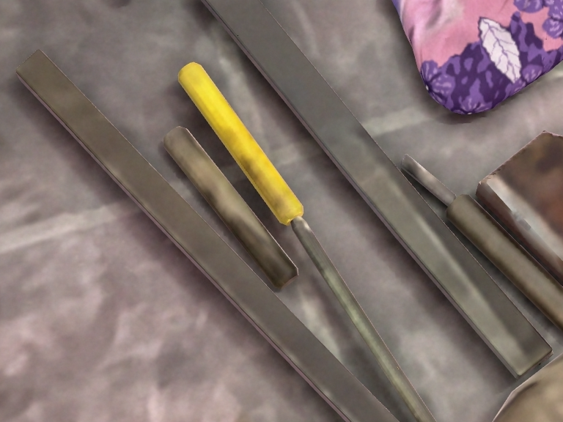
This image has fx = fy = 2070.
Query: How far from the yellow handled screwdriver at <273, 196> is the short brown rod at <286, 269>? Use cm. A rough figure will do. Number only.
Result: 3
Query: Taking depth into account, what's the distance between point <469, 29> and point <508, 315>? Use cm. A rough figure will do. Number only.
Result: 11
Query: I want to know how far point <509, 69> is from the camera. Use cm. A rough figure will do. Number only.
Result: 80
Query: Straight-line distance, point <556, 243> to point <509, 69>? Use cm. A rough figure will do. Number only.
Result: 7
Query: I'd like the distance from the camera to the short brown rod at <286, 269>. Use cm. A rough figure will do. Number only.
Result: 79
